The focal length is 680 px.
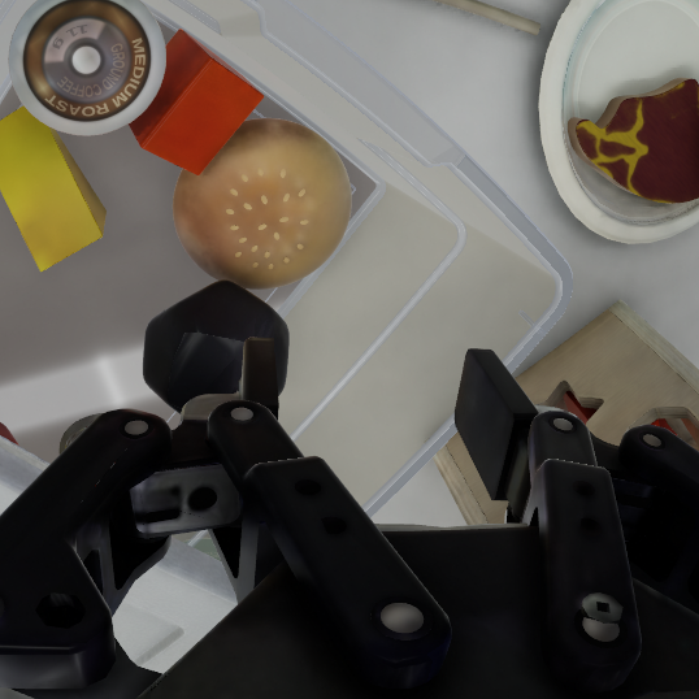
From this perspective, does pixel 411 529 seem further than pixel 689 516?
No

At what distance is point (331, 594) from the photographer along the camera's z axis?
0.243 feet

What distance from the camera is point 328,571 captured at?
7.7cm

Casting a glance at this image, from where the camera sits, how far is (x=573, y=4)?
0.827ft

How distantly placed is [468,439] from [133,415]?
84mm

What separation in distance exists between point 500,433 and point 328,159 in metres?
0.157

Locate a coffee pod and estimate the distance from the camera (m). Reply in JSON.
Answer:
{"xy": [86, 47], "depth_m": 0.185}

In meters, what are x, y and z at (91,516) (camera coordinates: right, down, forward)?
(-0.036, 0.024, 0.088)

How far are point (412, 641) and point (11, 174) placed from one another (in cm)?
23.4

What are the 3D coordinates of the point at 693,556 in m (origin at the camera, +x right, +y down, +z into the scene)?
(0.064, 0.038, 0.111)

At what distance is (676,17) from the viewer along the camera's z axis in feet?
0.921

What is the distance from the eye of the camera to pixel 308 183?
25.9 cm

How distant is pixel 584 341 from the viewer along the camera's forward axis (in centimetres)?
36.3

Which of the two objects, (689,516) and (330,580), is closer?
(330,580)

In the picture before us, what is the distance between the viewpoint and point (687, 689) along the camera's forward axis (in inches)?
2.76

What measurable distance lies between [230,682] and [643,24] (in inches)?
12.75

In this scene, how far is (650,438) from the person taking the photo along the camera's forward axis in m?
0.126
